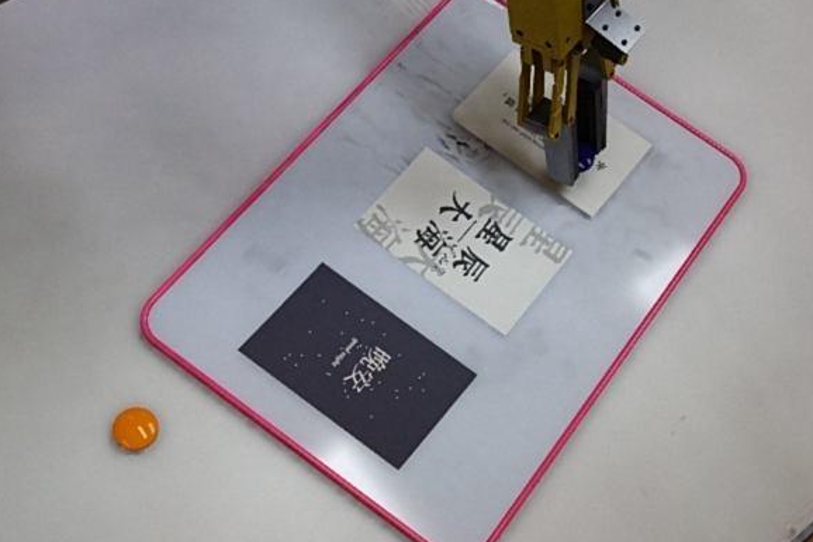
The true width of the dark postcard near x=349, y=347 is 9 cm.
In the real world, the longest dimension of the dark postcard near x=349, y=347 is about 14 cm.
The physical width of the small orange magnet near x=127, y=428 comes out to 3 cm.
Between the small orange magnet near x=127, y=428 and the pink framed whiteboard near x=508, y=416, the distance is 26 cm.
